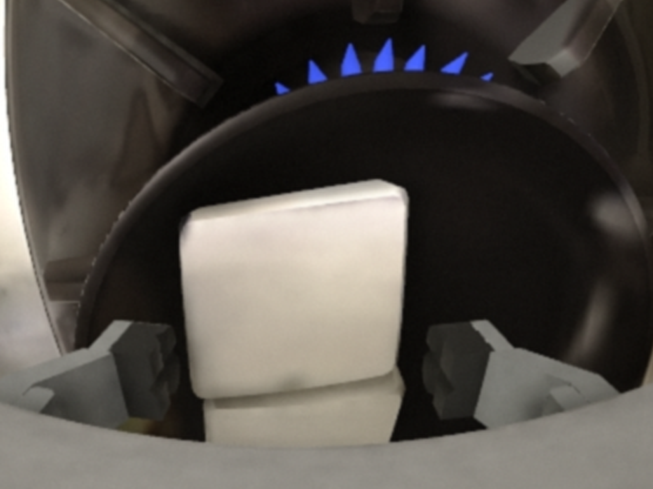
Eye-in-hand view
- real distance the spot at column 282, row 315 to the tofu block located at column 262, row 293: 0.007 m
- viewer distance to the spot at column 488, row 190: 0.115 m
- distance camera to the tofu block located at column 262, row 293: 0.088 m
